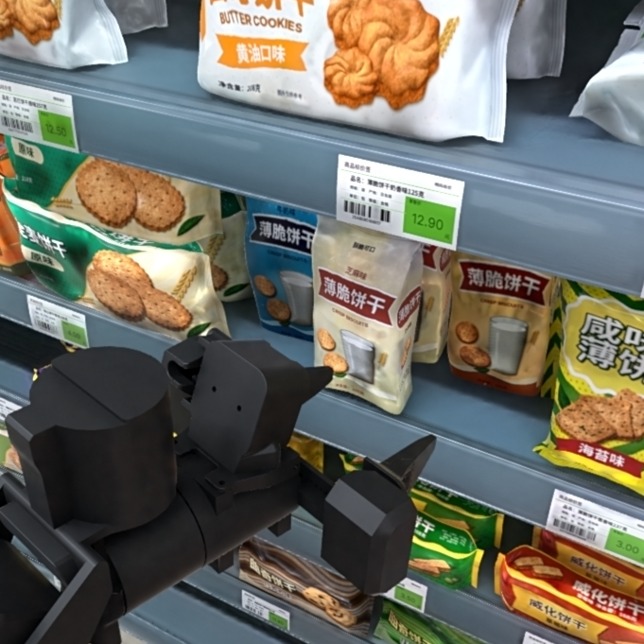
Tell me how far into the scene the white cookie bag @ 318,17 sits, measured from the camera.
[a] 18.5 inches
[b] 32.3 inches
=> a
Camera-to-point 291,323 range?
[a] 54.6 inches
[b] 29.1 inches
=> b
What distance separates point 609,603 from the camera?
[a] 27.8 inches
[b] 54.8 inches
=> a
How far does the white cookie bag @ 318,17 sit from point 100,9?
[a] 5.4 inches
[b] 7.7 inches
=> b
